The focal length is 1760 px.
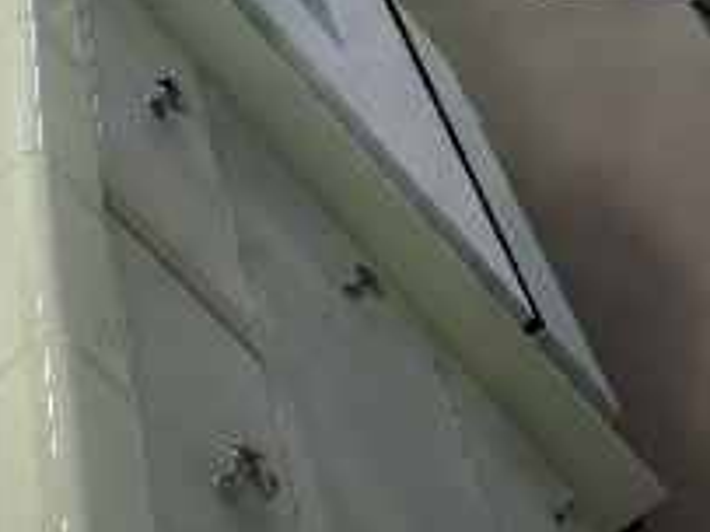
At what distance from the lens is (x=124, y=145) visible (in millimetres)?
1042

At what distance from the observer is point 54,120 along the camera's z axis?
926mm

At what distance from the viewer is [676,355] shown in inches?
74.00

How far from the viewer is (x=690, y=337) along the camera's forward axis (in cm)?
188.4

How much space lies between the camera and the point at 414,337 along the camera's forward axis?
1.429 meters

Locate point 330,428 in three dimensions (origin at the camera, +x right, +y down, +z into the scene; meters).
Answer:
(-0.013, 0.095, 1.051)

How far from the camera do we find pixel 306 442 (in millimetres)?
991

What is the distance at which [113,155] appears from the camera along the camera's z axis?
1.012 metres

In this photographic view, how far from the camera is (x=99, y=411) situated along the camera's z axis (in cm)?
73.3

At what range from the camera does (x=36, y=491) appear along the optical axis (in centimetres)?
67.7
